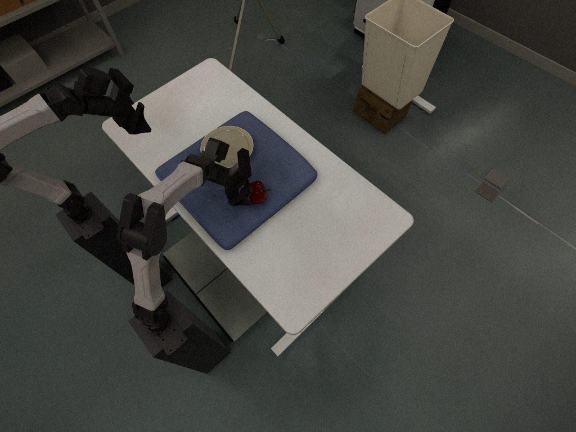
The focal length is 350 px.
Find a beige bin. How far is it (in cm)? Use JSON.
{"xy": [403, 71], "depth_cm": 186.0}
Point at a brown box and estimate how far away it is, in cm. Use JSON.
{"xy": [377, 110], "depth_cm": 223.3}
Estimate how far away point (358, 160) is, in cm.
222.7
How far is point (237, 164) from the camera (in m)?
1.032
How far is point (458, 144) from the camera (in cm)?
227.4
